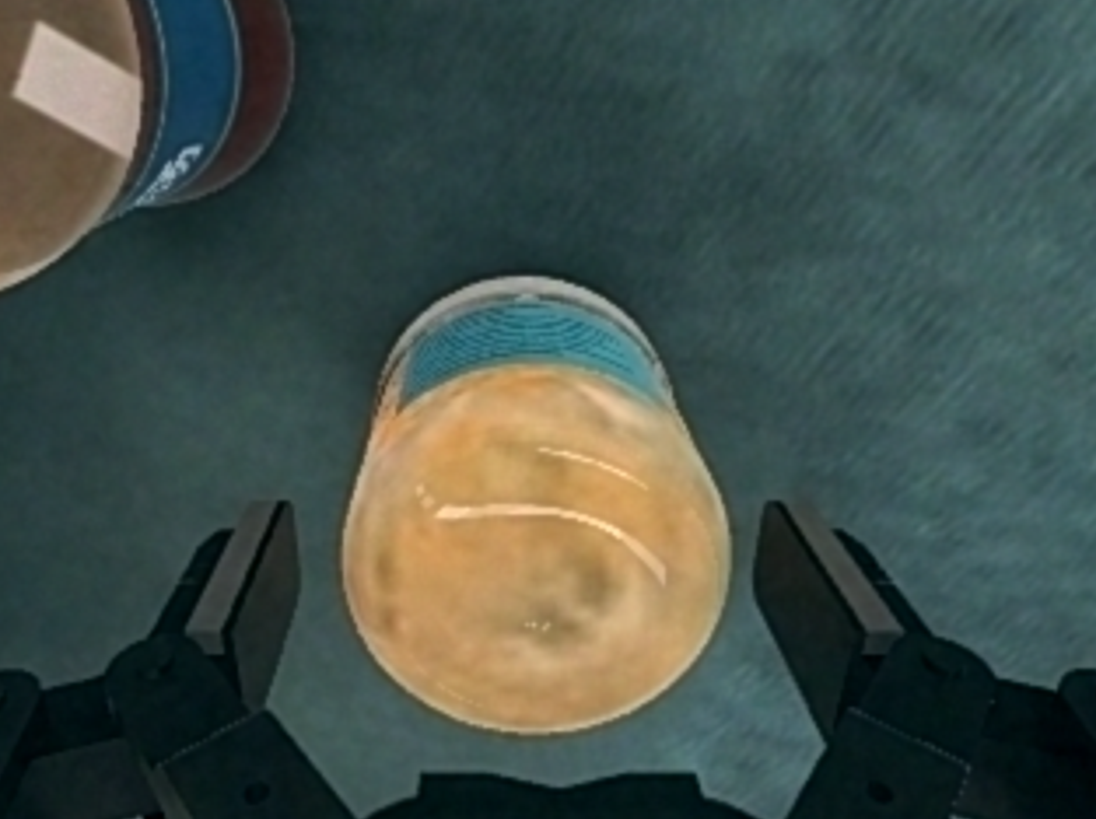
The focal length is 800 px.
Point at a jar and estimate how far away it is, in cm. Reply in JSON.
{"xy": [597, 498], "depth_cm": 11.8}
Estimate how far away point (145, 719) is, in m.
0.09
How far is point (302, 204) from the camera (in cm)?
19.3
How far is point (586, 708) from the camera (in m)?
0.13
